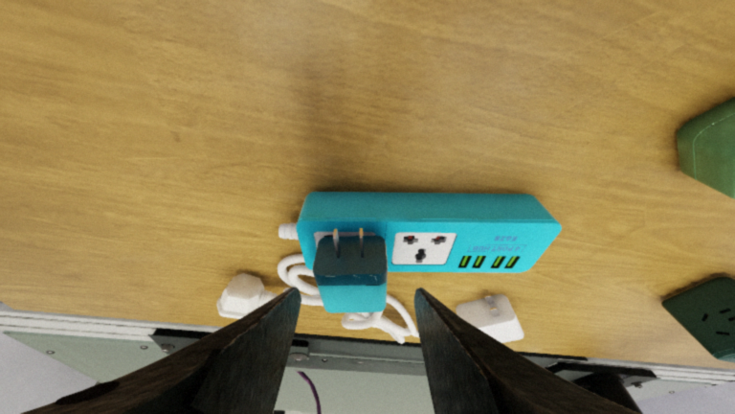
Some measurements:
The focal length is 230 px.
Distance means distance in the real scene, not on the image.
What's the straight distance from pixel (161,289) over to pixel (368,204)?
Roughly 24.5 centimetres
What's the straight distance from pixel (692,53) over to the small blue charger plug at (335,271)?
Roughly 19.2 centimetres
What's the straight distance from the blue power strip at (478,244) over to pixel (434,360)?
Roughly 7.9 centimetres
What's the straight distance from pixel (283,159) over to pixel (381,94)?
Roughly 6.8 centimetres
